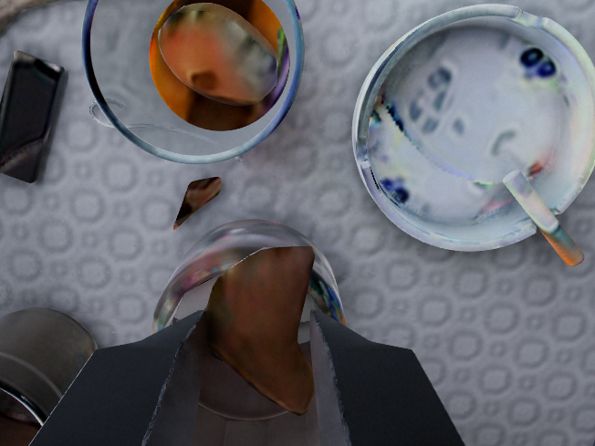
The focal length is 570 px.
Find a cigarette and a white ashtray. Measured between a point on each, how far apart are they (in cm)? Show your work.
Cigarette: at (561, 248), depth ≈ 21.8 cm
White ashtray: at (438, 125), depth ≈ 22.9 cm
Gap in the image plane ≈ 6.6 cm
Depth gap = 22.9 - 21.8 = 1.1 cm
Total distance = √(gap in the image plane² + depth gap²) = √(6.6² + 1.1²) = 6.7 cm
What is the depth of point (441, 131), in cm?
22.9
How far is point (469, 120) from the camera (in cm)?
22.8
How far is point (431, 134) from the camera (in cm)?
23.0
